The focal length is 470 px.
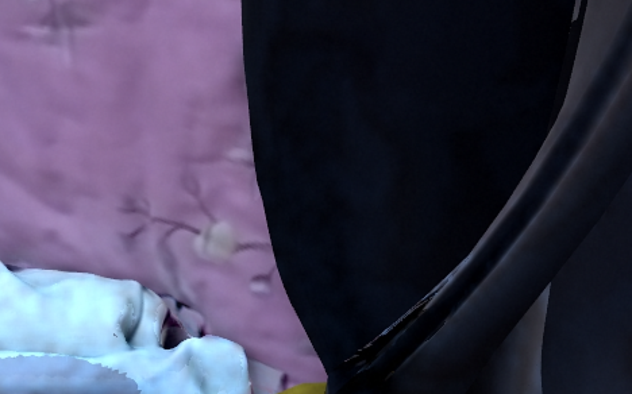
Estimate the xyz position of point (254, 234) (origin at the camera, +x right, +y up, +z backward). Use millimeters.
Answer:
(-32, -19, -252)

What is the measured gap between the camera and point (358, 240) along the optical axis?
220 millimetres

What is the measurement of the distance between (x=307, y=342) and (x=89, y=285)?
5.62 inches

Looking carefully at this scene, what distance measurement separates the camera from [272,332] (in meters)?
0.268

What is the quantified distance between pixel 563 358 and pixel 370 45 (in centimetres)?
12.7

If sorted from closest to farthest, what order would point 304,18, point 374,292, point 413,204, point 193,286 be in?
1. point 304,18
2. point 413,204
3. point 374,292
4. point 193,286

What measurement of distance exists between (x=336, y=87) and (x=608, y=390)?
0.485ft

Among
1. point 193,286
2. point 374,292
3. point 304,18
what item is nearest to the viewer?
point 304,18

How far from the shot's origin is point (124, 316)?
0.933 ft

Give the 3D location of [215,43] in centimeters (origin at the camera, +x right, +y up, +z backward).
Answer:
(-4.7, 7.2, -22.3)

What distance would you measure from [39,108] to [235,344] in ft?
0.579

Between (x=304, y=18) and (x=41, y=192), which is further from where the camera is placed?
(x=41, y=192)

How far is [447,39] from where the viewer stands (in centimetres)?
17.5

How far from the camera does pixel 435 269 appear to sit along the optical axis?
0.212 meters

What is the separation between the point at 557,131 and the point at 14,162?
1.053ft

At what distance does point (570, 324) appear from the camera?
0.138 meters

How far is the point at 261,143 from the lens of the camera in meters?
0.195

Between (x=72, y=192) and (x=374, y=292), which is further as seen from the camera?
(x=72, y=192)

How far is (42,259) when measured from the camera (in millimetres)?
332

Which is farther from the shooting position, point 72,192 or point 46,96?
point 72,192

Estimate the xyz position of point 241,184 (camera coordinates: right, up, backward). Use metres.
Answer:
(-0.038, 0.007, -0.247)

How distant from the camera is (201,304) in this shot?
296 millimetres

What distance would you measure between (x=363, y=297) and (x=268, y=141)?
9.1 cm
